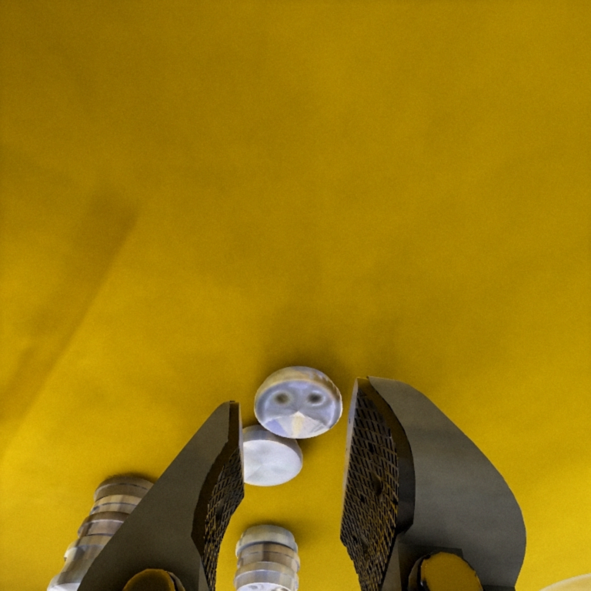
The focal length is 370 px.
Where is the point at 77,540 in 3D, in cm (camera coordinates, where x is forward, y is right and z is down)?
(11.8, -7.0, 7.9)

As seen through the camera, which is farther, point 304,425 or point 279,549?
point 279,549

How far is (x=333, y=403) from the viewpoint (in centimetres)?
10.5

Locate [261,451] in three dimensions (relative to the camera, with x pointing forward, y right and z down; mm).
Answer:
(117, -11, 50)

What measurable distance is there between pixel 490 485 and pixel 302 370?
0.183ft

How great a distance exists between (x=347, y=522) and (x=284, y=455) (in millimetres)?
29

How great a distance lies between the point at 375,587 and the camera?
2.99 inches

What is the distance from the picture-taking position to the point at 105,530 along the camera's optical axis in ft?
0.389

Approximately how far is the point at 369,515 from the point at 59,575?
0.098 m

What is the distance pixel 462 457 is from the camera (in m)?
0.060

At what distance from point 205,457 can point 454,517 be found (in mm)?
50

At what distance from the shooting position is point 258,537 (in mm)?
147

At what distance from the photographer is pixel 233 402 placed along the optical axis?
0.095 metres

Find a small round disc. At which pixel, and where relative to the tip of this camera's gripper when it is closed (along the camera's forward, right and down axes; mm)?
(318, 405), offset (0, 7, 0)

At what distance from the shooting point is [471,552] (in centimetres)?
5.8

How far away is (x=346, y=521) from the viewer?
0.096 meters

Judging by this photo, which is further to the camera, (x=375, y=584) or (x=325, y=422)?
(x=325, y=422)

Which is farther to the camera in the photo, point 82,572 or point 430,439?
point 82,572
